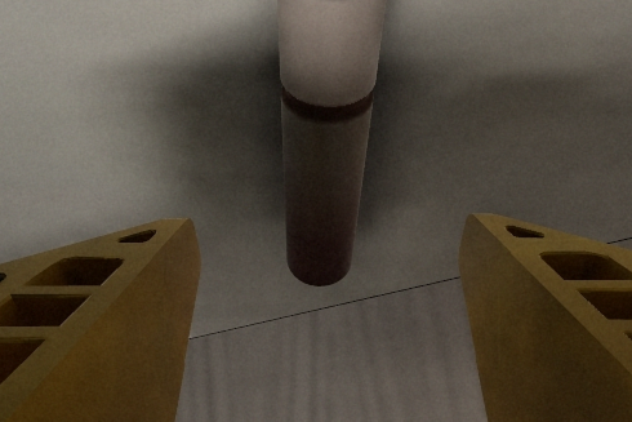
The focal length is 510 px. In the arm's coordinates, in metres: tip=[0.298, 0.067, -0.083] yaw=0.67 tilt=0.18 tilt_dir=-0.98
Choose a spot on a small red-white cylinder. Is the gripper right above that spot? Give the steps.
Small red-white cylinder: at (312, 1)
Where the gripper would land: (332, 192)
Error right in the picture: about -0.004 m
Error up in the picture: about 0.045 m
Picture right, in the arm's axes = (cos(yaw), sin(yaw)) = (cos(0.67), sin(0.67)) = (0.784, 0.621)
Picture up, in the arm's axes = (-sin(yaw), cos(yaw)) = (-0.621, 0.784)
Move = error right * picture right + error up * picture up = -0.004 * (0.784, 0.621) + 0.045 * (-0.621, 0.784) = (-0.031, 0.033) m
Goal = tip + move = (0.298, 0.067) + (-0.031, 0.033) = (0.267, 0.100) m
Length of the move = sqrt((-0.031)^2 + 0.033^2) = 0.045 m
Lined up (within 0.02 m)? 0.045 >= 0.02, so no
